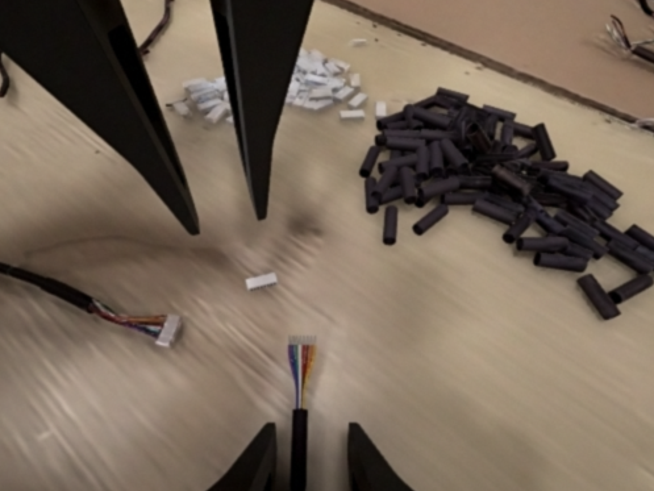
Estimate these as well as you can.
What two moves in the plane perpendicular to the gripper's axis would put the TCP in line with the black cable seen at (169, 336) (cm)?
Left by 5.8 centimeters and up by 1.9 centimeters.

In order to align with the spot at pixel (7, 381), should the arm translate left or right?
Left.

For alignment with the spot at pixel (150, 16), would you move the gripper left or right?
Left.

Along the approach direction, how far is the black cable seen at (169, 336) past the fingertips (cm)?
3.4 centimeters.

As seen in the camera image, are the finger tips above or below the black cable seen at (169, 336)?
Below.

